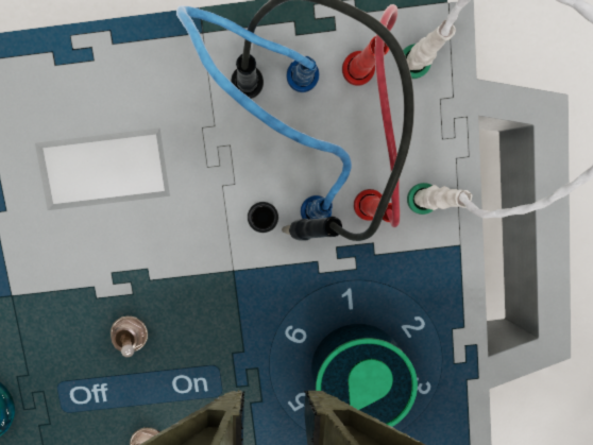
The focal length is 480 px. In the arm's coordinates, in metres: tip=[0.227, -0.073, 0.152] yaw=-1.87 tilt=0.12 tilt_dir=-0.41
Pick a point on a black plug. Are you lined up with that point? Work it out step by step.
Black plug: pixel (316, 229)
Where the gripper would land: (271, 327)
Error right in the image ≈ 0.014 m
Error up in the image ≈ 0.049 m
Image right, in the arm's axes = (cos(yaw), sin(yaw)) = (cos(-1.87), sin(-1.87)) = (-0.295, -0.956)
Image up, in the arm's axes = (-sin(yaw), cos(yaw)) = (0.956, -0.295)
Move = error right · image right + error up · image up = 0.014 · (-0.295, -0.956) + 0.049 · (0.956, -0.295) = (0.043, -0.028) m
Target = tip + move = (0.227, -0.073) + (0.043, -0.028) = (0.270, -0.101) m
Distance to move = √(0.043² + (-0.028)²) = 0.051 m
Lined up (within 0.02 m)? 0.051 ≥ 0.02, so no
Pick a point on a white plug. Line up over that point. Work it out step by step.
White plug: pixel (433, 202)
Where the gripper would land: (271, 327)
Error right in the image ≈ 0.063 m
Error up in the image ≈ 0.058 m
Image right, in the arm's axes = (cos(yaw), sin(yaw)) = (cos(-1.87), sin(-1.87)) = (-0.295, -0.956)
Image up, in the arm's axes = (-sin(yaw), cos(yaw)) = (0.956, -0.295)
Move = error right · image right + error up · image up = 0.063 · (-0.295, -0.956) + 0.058 · (0.956, -0.295) = (0.037, -0.077) m
Target = tip + move = (0.227, -0.073) + (0.037, -0.077) = (0.264, -0.150) m
Distance to move = √(0.037² + (-0.077)²) = 0.085 m
Lined up before moving (within 0.02 m)? 0.085 ≥ 0.02, so no
